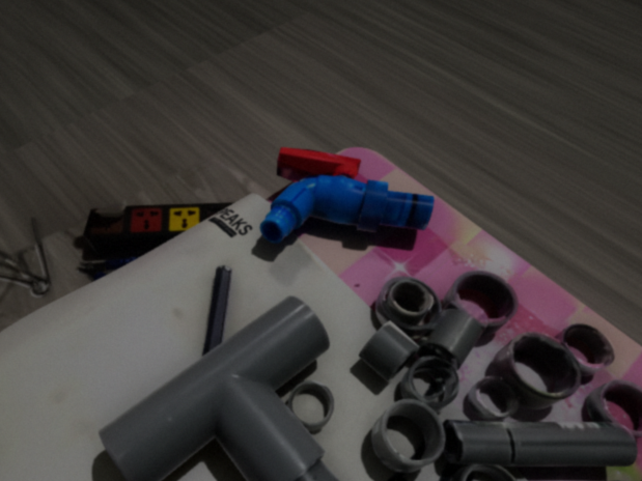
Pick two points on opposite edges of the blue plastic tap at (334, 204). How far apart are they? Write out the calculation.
Real size ≈ 9.1 cm
Edge pixels: (280, 194), (428, 222)
Size in the image = √((428 − 280)² + (222 − 194)²) = 151 px
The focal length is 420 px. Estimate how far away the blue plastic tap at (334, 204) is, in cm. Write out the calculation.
Distance = focal length × real size ÷ size in the image = 420 × 9.1 ÷ 151 = 25.3 cm
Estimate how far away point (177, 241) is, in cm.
27.1
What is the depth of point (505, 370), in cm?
21.5
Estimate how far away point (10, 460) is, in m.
0.20
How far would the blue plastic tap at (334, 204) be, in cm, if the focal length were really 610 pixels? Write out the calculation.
Distance = focal length × real size ÷ size in the image = 610 × 9.1 ÷ 151 = 36.8 cm
